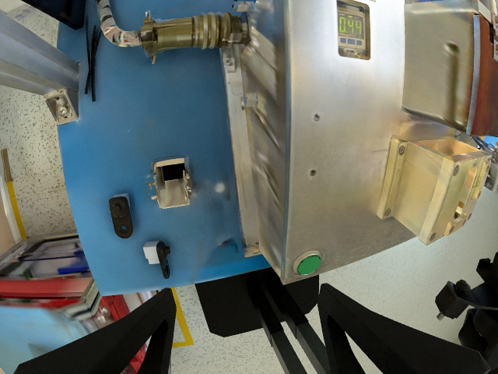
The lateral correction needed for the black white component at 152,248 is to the left.
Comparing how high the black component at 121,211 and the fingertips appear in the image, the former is higher.
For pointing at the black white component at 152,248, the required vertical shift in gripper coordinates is down.
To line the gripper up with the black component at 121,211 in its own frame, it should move 14.3 cm to the left and 2.9 cm down.
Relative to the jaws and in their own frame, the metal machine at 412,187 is 15.2 cm to the right, 2.0 cm up and 9.2 cm forward.
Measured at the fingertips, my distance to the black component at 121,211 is 21.3 cm.
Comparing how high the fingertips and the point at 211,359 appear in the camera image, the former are higher.
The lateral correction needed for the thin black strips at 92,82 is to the left.
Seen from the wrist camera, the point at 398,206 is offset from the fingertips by 15.1 cm to the right.
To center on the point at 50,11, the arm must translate left.
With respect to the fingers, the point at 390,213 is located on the right.
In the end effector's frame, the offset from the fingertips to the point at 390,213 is 14.6 cm to the right, 1.4 cm down and 11.0 cm forward.
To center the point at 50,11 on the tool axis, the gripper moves 21.0 cm to the left and 21.2 cm up.
